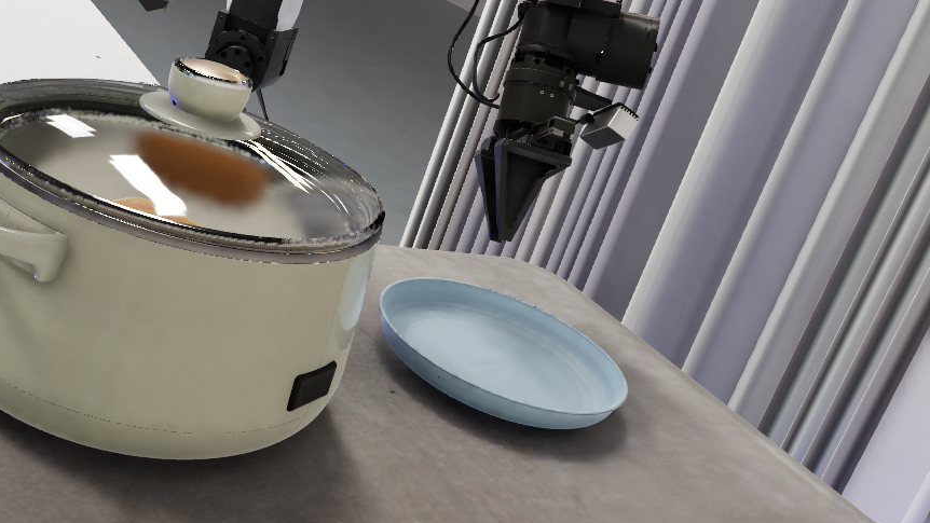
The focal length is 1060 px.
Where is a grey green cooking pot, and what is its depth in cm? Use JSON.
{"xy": [118, 325], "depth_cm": 50.2}
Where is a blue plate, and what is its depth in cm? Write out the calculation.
Location: (490, 357)
Edges: (379, 307), (622, 404)
Span in the image = √((622 - 379)² + (404 - 307)²) = 262 px
True span ≈ 19.3 cm
Depth = focal length · true span / span in the image = 1060 · 19.3 / 262 = 78.1 cm
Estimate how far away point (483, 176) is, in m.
0.903
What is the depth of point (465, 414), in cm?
72.3
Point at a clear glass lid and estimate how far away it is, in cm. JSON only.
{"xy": [153, 146], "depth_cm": 53.6}
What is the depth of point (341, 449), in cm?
63.0
